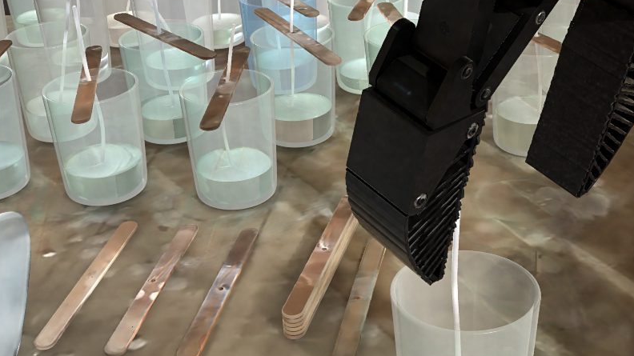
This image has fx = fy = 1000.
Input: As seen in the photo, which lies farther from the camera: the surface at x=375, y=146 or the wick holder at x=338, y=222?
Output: The wick holder at x=338, y=222
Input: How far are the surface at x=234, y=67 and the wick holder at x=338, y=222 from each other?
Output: 12.0 centimeters
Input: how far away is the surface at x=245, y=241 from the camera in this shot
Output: 55.3 centimeters
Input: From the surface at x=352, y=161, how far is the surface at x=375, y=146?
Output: 1.2 centimeters
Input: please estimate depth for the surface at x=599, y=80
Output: 34.7 centimeters
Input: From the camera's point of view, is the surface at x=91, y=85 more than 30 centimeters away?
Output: Yes
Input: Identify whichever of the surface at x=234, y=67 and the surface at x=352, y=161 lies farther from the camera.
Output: The surface at x=234, y=67
